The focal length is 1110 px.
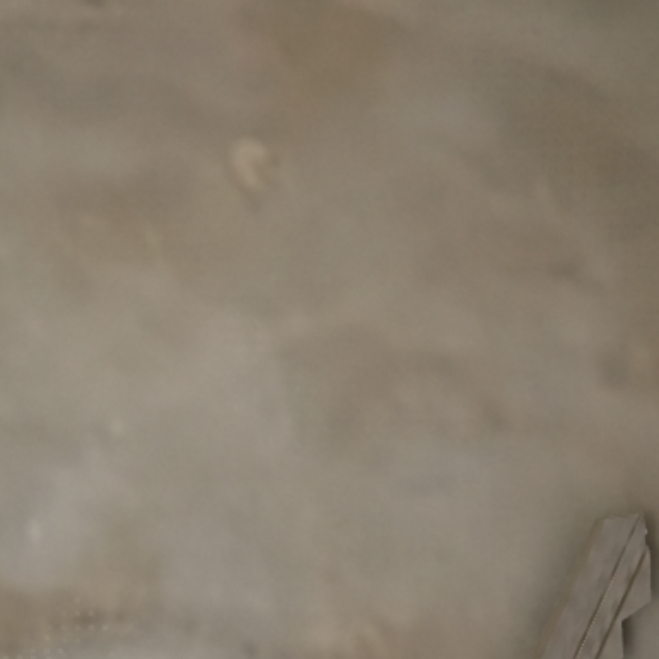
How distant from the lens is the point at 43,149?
10.2 centimetres

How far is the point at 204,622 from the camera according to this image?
0.095 m

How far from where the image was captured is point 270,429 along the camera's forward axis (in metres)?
0.097

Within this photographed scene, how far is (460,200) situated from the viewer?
0.100m

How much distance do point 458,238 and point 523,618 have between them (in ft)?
0.111

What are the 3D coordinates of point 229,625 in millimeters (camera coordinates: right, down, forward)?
(-9, 26, 95)

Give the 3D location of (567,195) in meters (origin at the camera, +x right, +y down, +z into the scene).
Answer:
(0.021, -0.012, 0.099)

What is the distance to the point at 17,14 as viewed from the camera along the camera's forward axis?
104 mm

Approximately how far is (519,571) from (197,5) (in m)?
0.058

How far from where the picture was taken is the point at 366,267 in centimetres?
9.9

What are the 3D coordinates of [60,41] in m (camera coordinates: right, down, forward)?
(-0.024, -0.026, 0.104)

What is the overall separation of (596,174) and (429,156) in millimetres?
15

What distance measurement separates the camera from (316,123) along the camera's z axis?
0.332 ft

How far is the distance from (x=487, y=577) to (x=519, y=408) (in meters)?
0.015

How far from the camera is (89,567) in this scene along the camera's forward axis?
0.096 meters

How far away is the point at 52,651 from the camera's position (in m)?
0.095

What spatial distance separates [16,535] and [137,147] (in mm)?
36

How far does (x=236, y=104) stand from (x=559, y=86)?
29 millimetres
